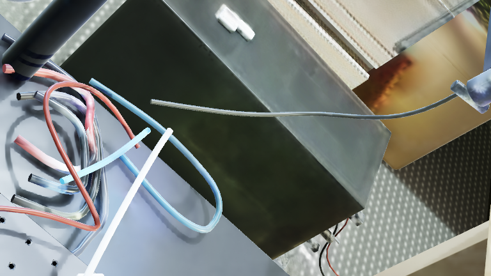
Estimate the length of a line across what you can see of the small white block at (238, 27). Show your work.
Actual size ≈ 7.2 cm
Edge pixels: (220, 12), (251, 38)
Size in the image = √((251 - 220)² + (38 - 12)²) = 40 px
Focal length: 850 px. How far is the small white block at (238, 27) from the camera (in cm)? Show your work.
Depth = focal length × actual size / size in the image = 850 × 7.2 / 40 = 153.0 cm
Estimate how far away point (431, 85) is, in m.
2.246
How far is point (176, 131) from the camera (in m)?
1.523
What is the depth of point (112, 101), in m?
1.533
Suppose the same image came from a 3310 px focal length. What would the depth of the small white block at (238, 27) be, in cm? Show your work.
Depth = focal length × actual size / size in the image = 3310 × 7.2 / 40 = 595.8 cm
